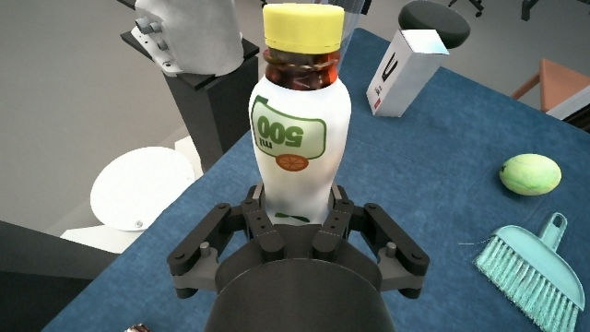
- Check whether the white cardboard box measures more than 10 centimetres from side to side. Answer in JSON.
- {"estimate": false}
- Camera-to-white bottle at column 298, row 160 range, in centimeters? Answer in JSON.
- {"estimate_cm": 12.8}
